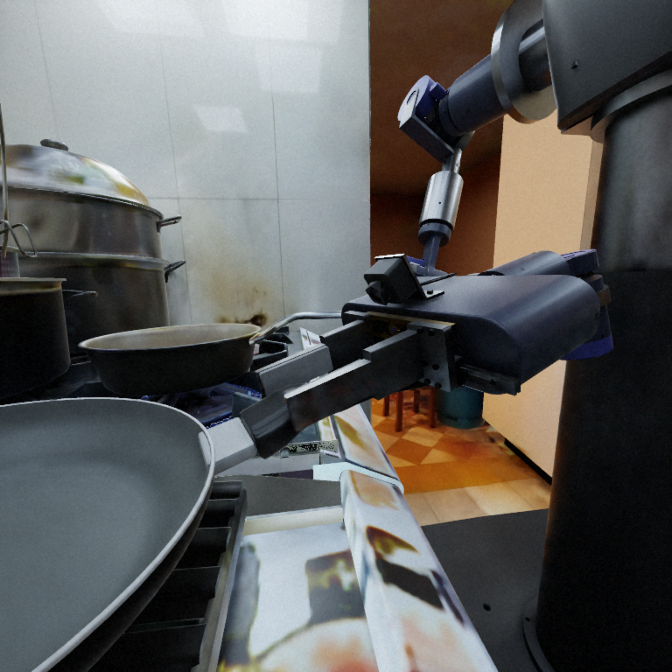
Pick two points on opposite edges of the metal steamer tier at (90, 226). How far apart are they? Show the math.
True span ≈ 10.0 cm
Edges: (88, 253), (95, 192)
Span in the image = sqrt((95 - 88)^2 + (253 - 192)^2) = 61 px
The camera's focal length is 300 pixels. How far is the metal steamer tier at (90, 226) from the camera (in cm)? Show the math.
Distance from the camera = focal length * true span / span in the image = 300 * 10.0 / 61 = 49.2 cm
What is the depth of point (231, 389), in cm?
42.6
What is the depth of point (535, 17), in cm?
47.8
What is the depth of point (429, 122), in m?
0.658
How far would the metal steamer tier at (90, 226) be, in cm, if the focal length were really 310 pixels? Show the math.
Distance from the camera = focal length * true span / span in the image = 310 * 10.0 / 61 = 50.8 cm
